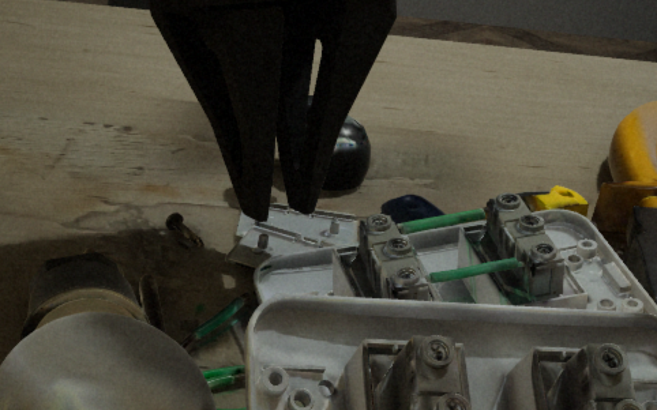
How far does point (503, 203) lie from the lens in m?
0.406

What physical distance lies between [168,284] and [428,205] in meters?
0.101

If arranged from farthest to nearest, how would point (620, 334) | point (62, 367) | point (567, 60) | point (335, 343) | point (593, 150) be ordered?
point (567, 60) → point (593, 150) → point (620, 334) → point (335, 343) → point (62, 367)

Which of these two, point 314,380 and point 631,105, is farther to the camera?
point 631,105

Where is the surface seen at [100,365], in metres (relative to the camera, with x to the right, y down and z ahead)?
(-0.052, 0.037, 0.296)

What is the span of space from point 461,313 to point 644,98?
0.342 m

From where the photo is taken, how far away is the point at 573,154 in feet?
1.855

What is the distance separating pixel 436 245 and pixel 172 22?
0.380 feet

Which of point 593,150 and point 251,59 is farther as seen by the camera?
point 593,150

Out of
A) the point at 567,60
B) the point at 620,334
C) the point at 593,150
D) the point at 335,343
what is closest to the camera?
the point at 335,343

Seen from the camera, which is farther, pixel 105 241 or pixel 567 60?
pixel 567 60

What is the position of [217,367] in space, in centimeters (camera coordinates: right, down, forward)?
(-3.3, 4.9, 38.9)

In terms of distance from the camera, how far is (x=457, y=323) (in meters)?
0.330

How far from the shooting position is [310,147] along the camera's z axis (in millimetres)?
424

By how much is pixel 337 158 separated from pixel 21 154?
12.1 centimetres

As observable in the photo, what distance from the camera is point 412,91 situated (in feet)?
1.988

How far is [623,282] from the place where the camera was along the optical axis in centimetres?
41.4

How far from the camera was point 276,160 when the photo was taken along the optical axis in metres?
0.522

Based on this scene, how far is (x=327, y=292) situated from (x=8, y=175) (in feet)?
0.456

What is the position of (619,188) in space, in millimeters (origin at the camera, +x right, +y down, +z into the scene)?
(111, -6, 493)

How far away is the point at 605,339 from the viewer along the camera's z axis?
33.8cm

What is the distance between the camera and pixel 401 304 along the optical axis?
322 mm
